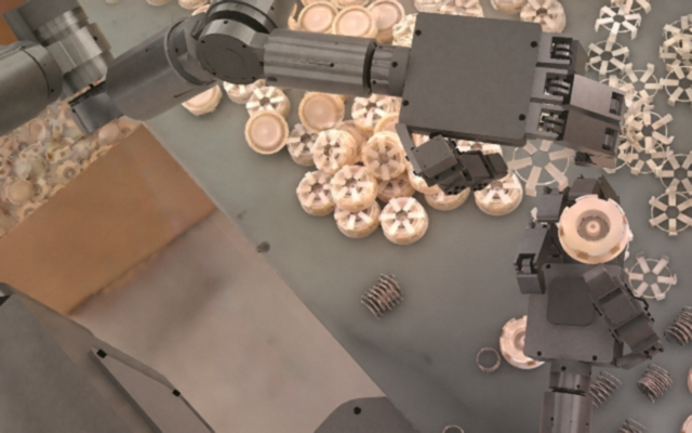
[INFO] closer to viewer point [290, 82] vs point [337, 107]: point [290, 82]
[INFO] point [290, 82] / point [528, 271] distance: 0.32 meters
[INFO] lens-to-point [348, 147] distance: 1.24 meters
